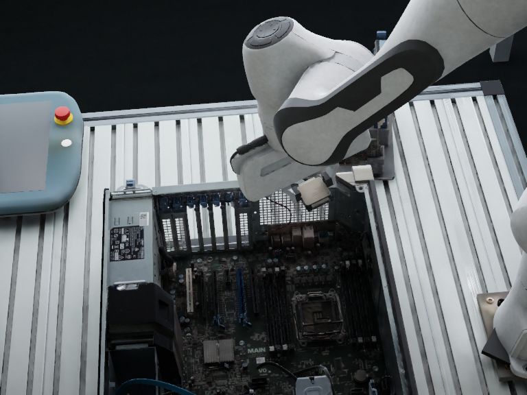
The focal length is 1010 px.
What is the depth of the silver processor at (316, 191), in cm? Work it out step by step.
True size ≈ 4.0 cm
Edge pixels: (302, 198), (326, 187)
Apparent size = √((326 − 302)² + (198 − 187)²) = 26 px
Distance from the camera = focal length × true size ÷ apparent size = 1010 × 4.0 ÷ 26 = 155.4 cm
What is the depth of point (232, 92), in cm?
315.4
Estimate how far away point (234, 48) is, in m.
3.291
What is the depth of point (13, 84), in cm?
320.7
